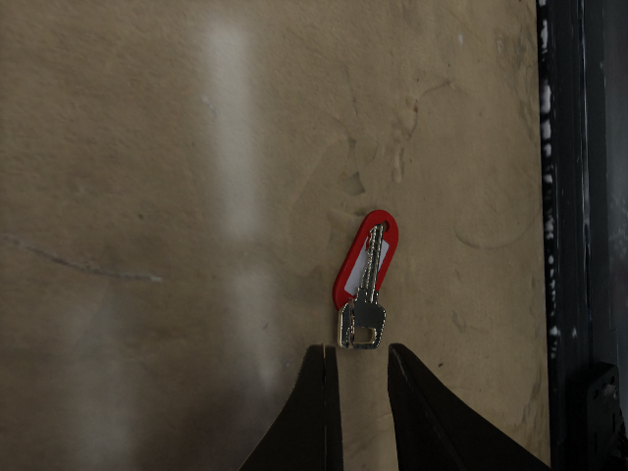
1. I'd like to know the distance between the red key tag at 373,259 and point 260,259. (in cm) Number only.
5.0
2. Can you measure point 54,92 to point 557,419? (in cm) Number only.
33.6
3. what is distance of the red key tag at 373,259 to the camera
(in cm) Number only.
14.3
